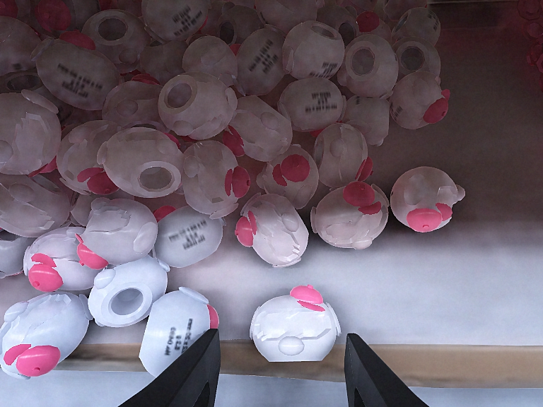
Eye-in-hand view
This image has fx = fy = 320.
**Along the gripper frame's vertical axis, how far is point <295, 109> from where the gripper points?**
Up 3 inches

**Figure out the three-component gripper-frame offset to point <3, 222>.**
Left 4 inches, up 1 inch, forward 0 inches

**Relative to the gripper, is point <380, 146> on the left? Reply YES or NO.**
NO

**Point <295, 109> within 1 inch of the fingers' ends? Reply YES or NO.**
NO

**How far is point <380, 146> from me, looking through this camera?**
6 inches

